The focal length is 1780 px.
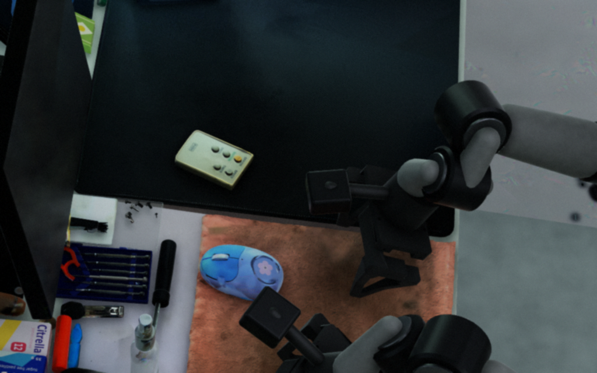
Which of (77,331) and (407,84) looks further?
(407,84)

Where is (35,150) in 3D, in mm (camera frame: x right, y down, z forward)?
(-263, -36, 1784)

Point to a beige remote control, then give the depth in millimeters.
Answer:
(225,173), 2053 millimeters

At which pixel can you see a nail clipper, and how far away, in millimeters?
(88, 310), 1931 millimeters

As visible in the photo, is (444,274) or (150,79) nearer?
(444,274)

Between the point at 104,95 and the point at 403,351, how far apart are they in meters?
0.682

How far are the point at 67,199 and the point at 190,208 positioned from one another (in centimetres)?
17.1

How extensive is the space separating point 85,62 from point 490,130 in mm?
516

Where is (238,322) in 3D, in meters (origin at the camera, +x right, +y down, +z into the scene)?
(-0.066, 0.148, 1.947)

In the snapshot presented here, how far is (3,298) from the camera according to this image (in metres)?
1.915

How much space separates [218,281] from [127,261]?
0.356 ft

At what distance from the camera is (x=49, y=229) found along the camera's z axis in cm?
184.4

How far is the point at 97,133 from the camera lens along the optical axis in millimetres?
2090

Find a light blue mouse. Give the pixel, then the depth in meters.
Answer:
[239,272], 1.950 meters

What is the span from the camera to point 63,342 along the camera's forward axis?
1895 millimetres

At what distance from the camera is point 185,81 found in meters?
2.151

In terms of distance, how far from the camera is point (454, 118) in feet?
5.751

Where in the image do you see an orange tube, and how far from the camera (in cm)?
(62, 352), 188.8 cm

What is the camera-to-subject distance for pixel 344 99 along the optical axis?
2158mm

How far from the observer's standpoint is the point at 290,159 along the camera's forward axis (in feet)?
6.869

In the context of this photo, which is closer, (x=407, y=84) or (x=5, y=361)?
(x=5, y=361)
